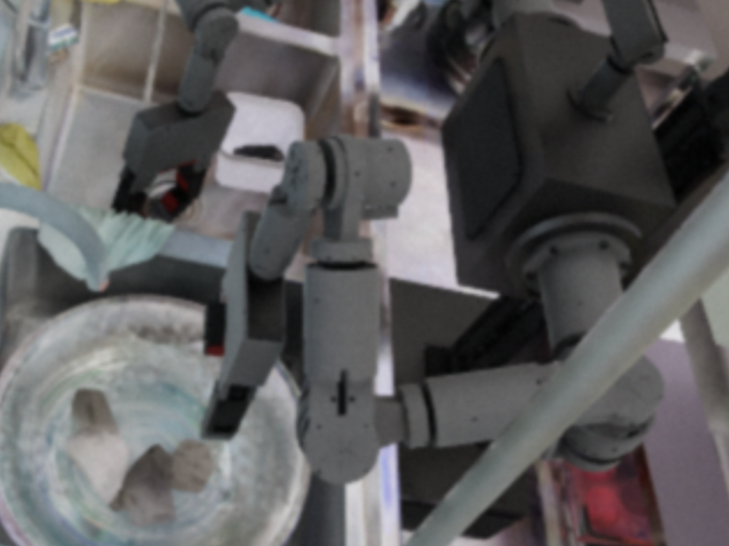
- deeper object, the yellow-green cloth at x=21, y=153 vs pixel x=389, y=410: The yellow-green cloth at x=21, y=153
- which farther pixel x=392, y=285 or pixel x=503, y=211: Pixel x=392, y=285
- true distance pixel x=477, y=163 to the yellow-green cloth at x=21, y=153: 0.679m
